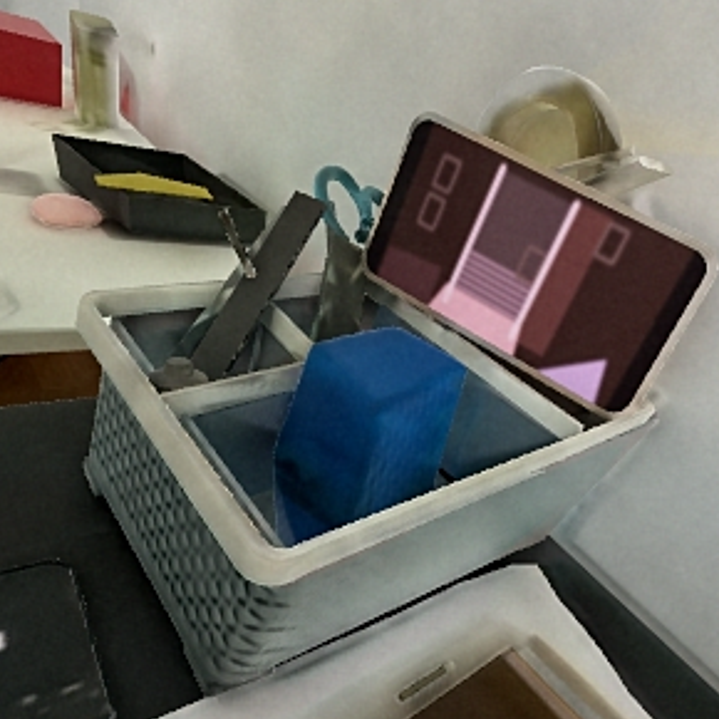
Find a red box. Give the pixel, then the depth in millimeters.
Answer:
(26, 73), 790 millimeters

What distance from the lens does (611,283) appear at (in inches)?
10.01

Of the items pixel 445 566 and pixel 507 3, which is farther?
pixel 507 3

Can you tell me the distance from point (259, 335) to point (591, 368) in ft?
0.531

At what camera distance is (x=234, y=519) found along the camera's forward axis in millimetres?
166

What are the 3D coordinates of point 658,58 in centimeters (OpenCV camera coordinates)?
(14.8, -14.6, 28.4)

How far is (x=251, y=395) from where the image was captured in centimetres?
23.5

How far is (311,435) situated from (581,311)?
0.141 m

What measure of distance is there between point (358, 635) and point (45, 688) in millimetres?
107

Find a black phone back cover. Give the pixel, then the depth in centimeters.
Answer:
[13, 660], 19.8 centimeters

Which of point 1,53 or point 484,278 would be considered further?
point 1,53

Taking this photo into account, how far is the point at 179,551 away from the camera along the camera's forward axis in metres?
0.212

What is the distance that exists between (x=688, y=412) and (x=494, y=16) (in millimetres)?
267

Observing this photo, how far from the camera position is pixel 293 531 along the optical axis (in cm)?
22.4

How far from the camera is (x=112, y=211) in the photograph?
0.553 meters

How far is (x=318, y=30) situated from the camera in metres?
0.540

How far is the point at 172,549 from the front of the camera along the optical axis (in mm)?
216

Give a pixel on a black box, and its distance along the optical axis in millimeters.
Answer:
(112,182), 496 millimeters

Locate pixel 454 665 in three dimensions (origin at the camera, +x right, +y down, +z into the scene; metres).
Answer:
(0.040, 0.131, 0.220)

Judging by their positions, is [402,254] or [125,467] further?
[402,254]
